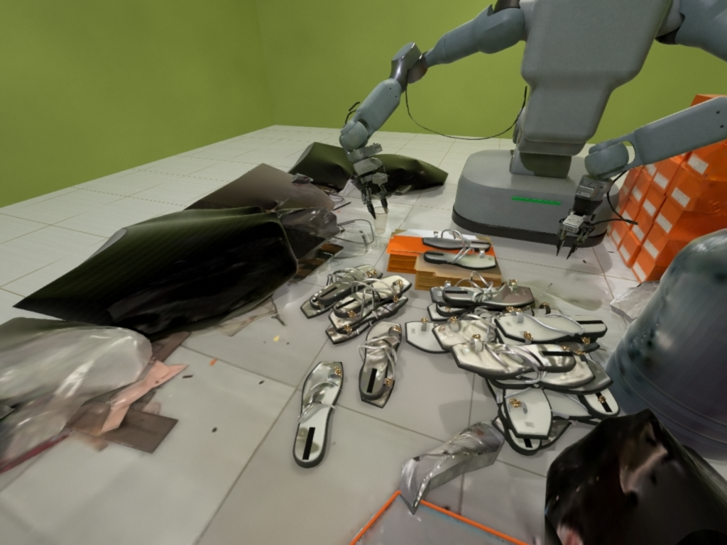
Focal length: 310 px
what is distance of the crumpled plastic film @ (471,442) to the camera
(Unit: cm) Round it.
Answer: 62 centimeters or so.
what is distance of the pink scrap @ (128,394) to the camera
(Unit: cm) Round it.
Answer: 72 centimeters or so.
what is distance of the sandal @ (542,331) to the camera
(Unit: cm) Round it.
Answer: 73 centimeters or so.
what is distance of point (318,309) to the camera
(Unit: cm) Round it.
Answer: 96 centimeters or so.
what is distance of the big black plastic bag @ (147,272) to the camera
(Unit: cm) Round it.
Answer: 94 centimeters or so.
